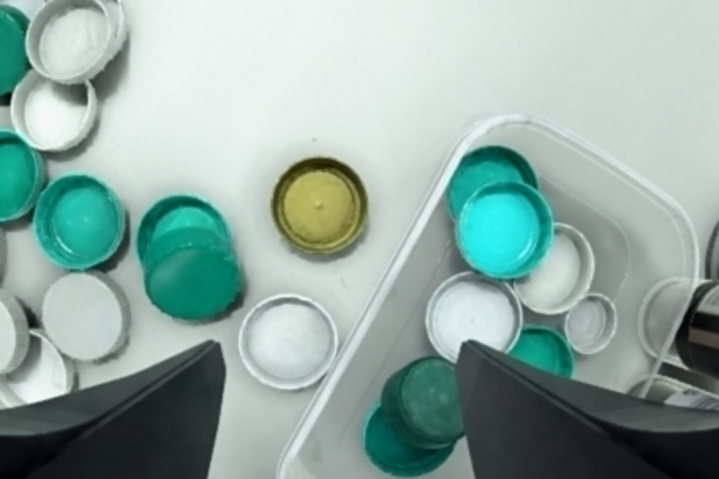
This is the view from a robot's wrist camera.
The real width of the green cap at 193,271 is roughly 3.9 centimetres.
